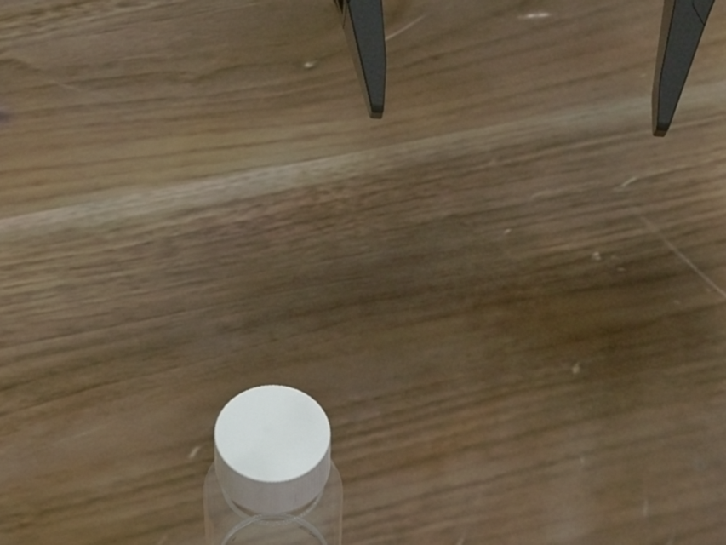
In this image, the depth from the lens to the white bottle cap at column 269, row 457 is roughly 1.00 metres.
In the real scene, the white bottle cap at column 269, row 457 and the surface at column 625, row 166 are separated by 0.24 metres, point to point.
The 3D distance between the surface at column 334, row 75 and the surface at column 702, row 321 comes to 0.17 metres.
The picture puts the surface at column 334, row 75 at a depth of 1.20 metres.
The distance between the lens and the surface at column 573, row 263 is 1.15 metres.
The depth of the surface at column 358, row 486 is 1.09 metres.
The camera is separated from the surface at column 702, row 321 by 1.13 metres.
